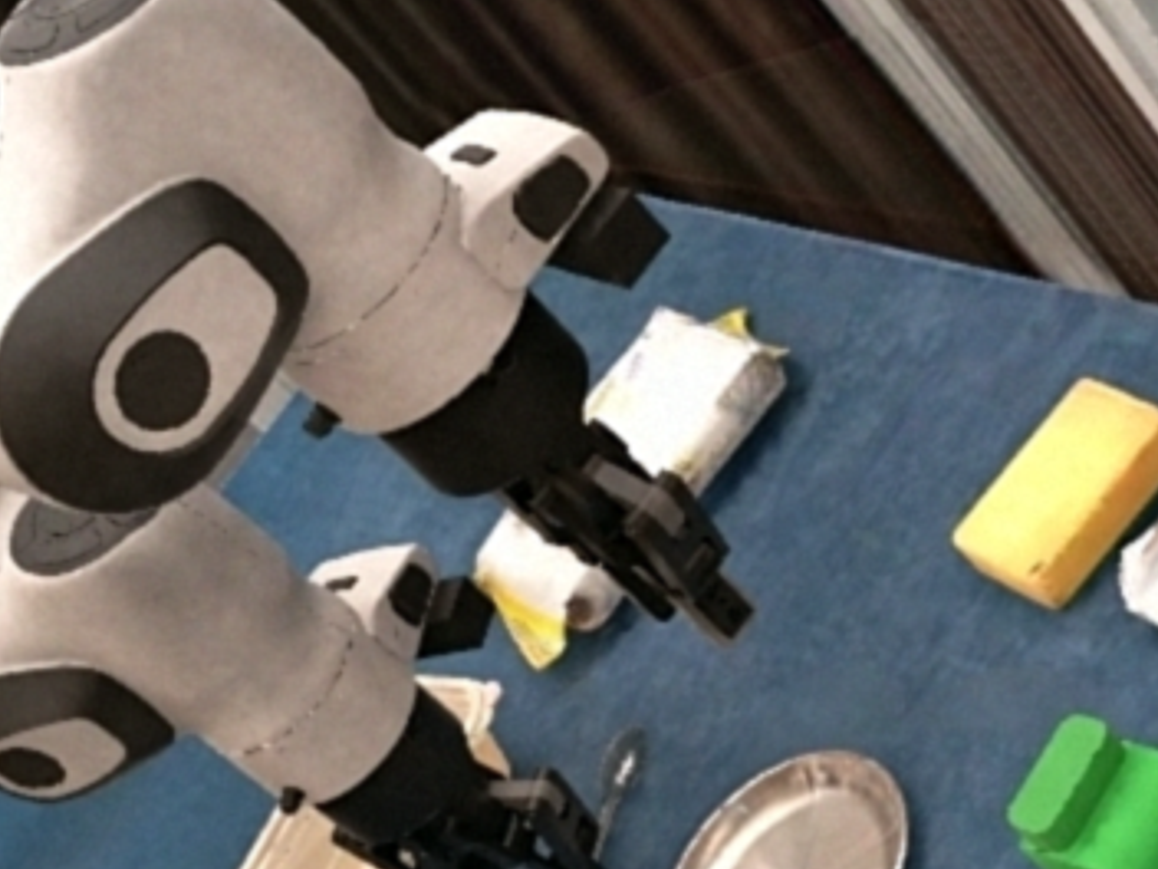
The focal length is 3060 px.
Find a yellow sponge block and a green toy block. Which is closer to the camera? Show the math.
Yellow sponge block: pixel (1130, 449), depth ~ 146.6 cm
Green toy block: pixel (1130, 811), depth ~ 132.6 cm
Comparison: 132.6 < 146.6
Closer to the camera: green toy block
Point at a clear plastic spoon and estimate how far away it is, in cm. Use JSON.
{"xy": [620, 758], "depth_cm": 157.0}
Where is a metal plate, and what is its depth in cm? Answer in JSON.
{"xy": [833, 857], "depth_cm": 145.7}
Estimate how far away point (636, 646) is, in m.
1.630
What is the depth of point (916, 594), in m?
1.536
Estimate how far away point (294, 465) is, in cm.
191.6
